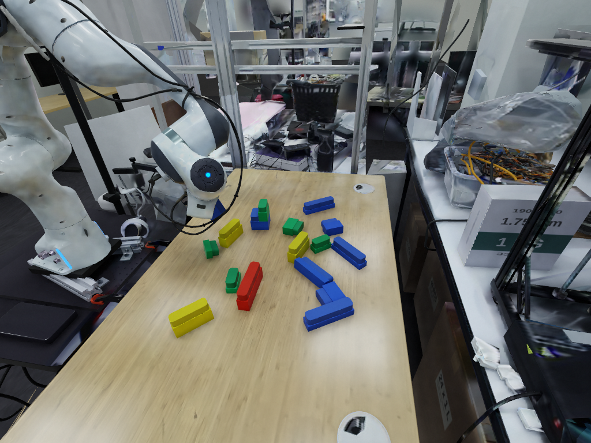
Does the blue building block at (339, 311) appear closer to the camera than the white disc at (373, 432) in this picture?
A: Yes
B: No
B: No
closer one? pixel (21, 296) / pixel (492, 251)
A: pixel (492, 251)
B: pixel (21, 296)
A: pixel (492, 251)
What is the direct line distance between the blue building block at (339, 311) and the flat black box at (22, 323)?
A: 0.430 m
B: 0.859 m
B: 0.859 m
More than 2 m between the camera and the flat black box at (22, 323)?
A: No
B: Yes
A: No
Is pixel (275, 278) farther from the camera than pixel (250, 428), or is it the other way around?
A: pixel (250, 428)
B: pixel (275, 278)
B: pixel (275, 278)
